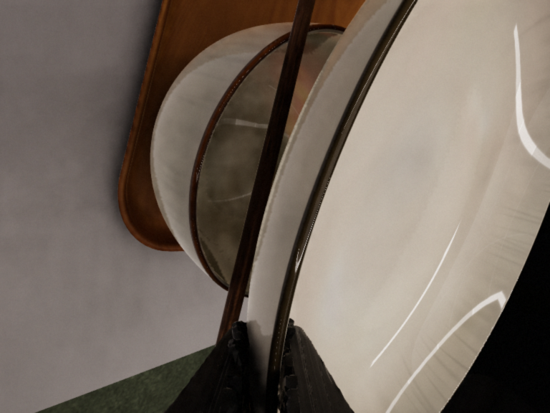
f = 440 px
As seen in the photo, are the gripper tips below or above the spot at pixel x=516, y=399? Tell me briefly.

In the photo, the gripper tips are above the spot at pixel x=516, y=399.

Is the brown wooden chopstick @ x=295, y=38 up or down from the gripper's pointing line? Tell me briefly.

Move up.

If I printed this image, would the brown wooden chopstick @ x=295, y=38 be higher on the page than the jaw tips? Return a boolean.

True.

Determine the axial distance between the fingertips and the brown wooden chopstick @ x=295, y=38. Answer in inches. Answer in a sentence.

The remaining forward travel before the fingers are even with the brown wooden chopstick @ x=295, y=38 is 3.1 in.

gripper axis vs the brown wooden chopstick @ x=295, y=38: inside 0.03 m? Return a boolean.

false

